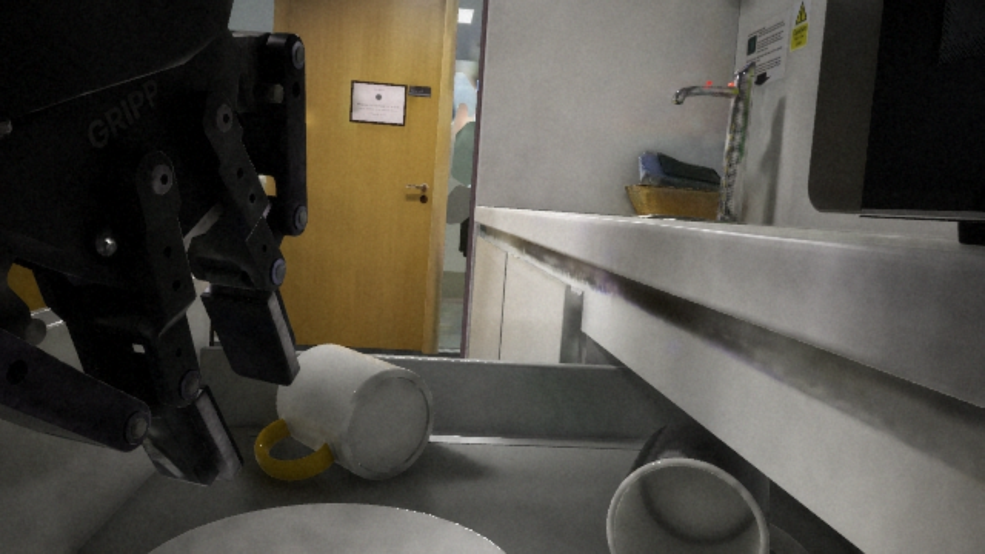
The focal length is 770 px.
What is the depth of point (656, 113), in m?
1.772
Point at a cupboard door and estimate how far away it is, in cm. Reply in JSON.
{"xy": [540, 334], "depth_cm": 82.1}
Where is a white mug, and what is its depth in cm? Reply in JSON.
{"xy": [353, 399], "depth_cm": 52.9}
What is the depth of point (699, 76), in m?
1.773
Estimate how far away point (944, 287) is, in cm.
19.1
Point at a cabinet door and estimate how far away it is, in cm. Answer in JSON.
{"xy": [487, 266], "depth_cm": 144.5}
